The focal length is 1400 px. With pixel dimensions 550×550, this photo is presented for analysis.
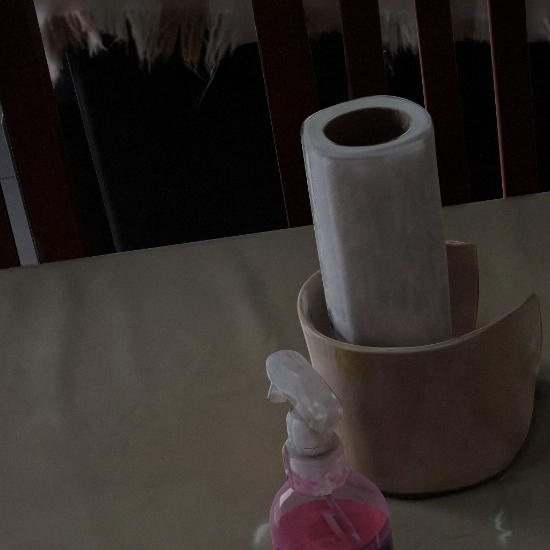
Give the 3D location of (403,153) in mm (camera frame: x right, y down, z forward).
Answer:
(66, -62, 714)

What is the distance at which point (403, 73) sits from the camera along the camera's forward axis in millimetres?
1821

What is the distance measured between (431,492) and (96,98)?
3.666 ft

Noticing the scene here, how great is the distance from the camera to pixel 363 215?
0.732 metres

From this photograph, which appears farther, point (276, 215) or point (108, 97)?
point (276, 215)

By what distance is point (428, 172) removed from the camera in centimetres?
73.1

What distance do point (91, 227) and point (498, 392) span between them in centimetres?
122.4

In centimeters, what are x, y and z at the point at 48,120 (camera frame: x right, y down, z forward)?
(-19.1, -13.1, 117.6)

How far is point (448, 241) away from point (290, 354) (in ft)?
0.792

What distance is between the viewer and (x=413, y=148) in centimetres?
71.6

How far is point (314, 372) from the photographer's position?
24.16 inches

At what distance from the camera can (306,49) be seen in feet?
3.692

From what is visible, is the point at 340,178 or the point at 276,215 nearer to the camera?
the point at 340,178

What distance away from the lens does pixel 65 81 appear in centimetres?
188.3

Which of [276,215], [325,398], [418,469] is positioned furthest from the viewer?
[276,215]

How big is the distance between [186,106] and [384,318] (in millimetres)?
1090

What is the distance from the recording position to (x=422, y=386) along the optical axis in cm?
74.9
